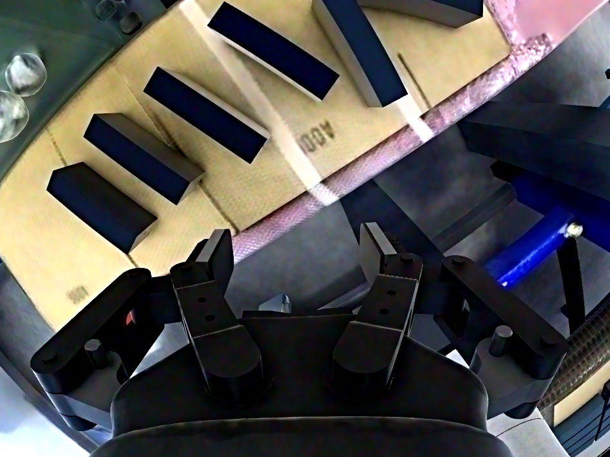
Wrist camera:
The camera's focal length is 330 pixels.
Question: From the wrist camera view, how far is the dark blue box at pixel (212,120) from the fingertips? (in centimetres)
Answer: 23.7 centimeters

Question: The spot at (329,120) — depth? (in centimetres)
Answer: 42.2 centimeters

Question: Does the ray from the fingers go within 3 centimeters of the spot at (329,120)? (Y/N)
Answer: N

